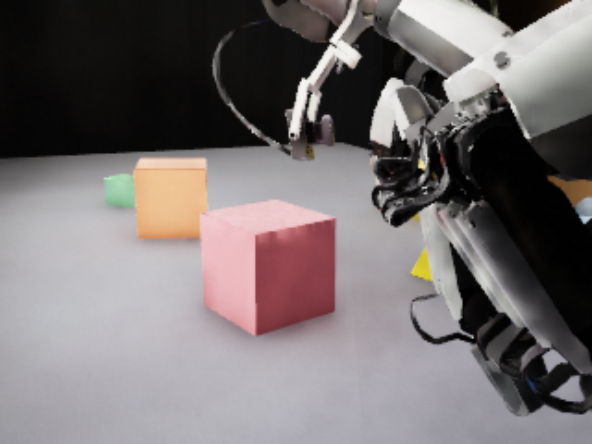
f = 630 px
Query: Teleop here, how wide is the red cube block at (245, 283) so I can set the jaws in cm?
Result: approx. 8.0 centimetres
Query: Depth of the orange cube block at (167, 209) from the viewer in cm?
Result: approx. 52.7 centimetres
